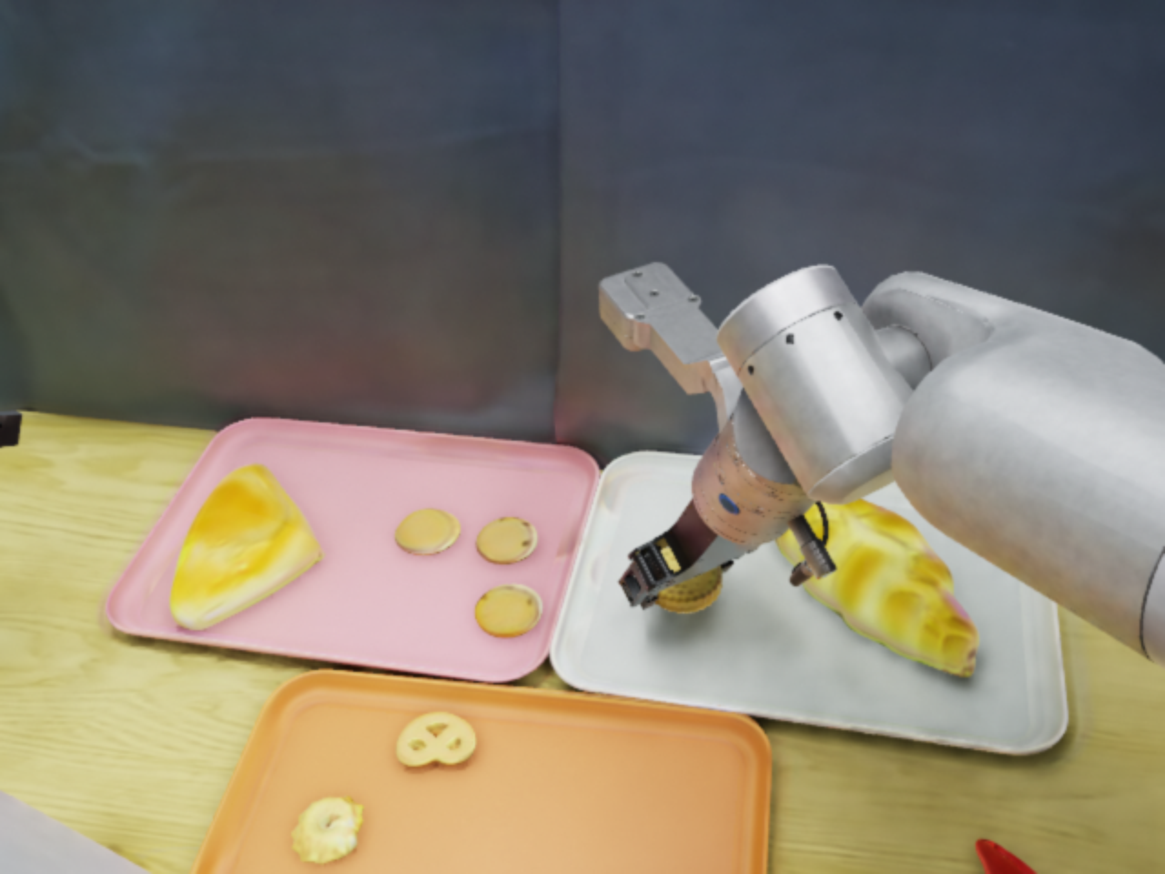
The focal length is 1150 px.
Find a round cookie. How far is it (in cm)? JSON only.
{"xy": [508, 603], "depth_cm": 74.7}
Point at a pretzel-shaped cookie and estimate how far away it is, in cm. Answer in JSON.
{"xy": [441, 736], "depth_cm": 67.4}
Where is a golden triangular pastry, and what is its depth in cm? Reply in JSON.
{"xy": [235, 532], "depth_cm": 76.8}
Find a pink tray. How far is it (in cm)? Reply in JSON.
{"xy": [379, 487], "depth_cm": 85.2}
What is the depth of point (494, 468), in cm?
85.9
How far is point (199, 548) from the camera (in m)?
0.76
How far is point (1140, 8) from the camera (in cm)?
56.5
